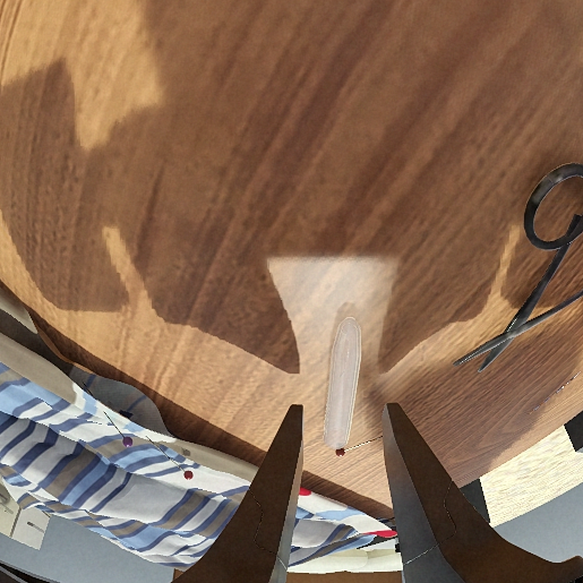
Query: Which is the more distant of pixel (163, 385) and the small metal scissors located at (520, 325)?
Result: pixel (163, 385)
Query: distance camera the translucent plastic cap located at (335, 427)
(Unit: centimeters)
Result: 11.9cm
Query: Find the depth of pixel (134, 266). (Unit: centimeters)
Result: 9.0cm
